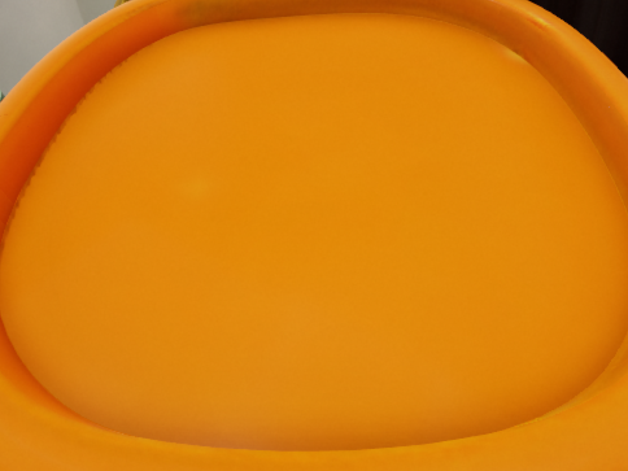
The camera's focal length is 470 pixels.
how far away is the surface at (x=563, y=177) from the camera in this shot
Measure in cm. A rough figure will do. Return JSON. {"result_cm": 7}
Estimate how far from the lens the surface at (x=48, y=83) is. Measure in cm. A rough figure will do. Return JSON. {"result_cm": 8}
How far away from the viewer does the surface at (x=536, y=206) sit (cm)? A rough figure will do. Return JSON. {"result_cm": 6}
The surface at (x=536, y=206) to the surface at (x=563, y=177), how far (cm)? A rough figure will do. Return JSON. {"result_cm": 1}
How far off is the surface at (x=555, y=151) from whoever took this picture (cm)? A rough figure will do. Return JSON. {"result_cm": 7}
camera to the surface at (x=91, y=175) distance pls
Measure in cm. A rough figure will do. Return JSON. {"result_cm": 7}
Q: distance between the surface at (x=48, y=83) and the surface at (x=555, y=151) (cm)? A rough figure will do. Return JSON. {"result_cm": 9}
